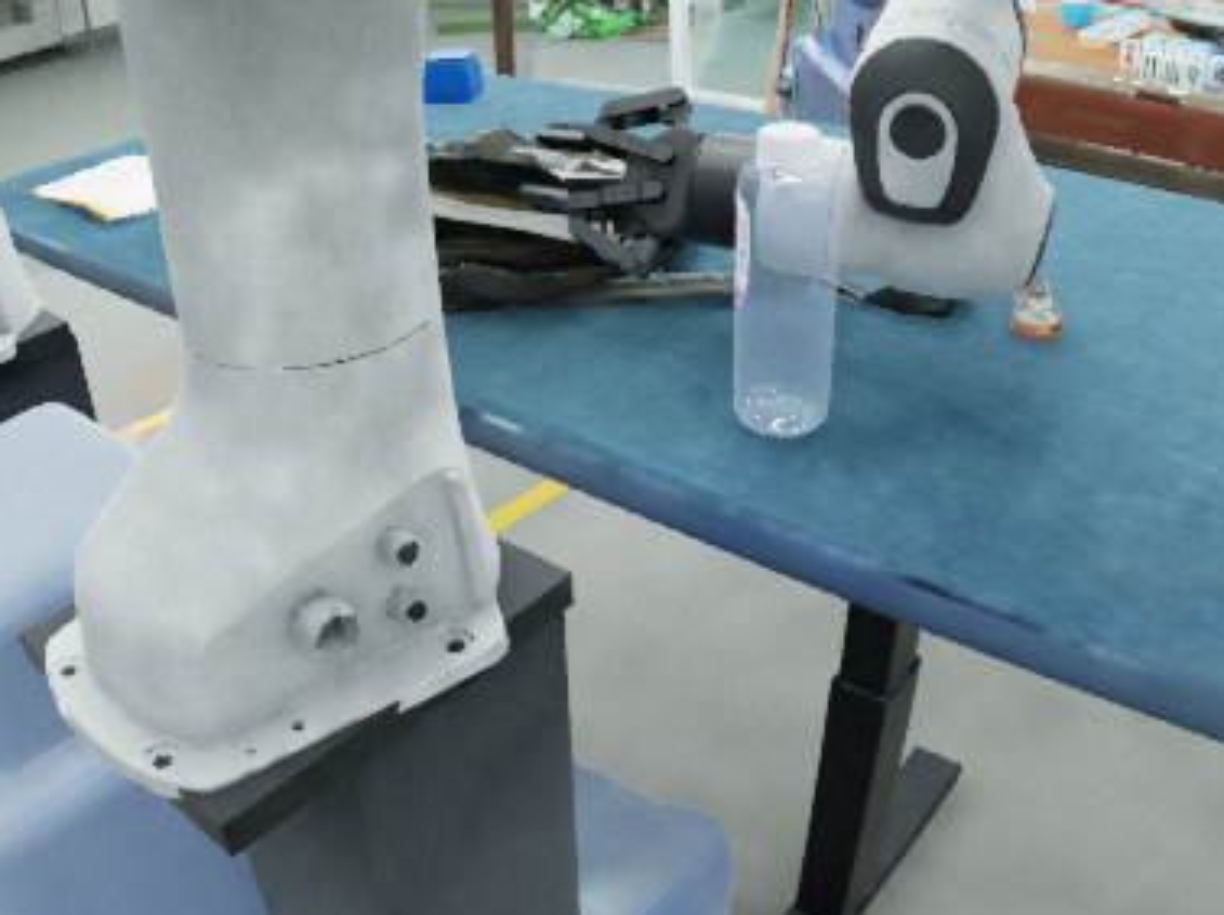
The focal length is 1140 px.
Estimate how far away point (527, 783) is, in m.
0.572
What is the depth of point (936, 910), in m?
1.165
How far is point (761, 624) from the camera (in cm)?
166.7
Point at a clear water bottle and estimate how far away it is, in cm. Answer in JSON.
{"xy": [771, 209], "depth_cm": 58.1}
